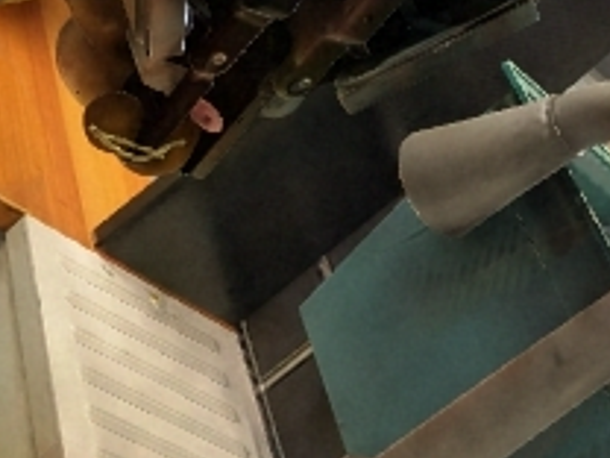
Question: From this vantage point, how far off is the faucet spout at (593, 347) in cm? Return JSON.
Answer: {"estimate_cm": 39.9}

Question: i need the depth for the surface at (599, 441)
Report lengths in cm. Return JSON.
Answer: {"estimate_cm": 42.5}

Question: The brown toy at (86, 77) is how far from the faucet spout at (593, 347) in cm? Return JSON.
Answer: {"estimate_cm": 15.7}

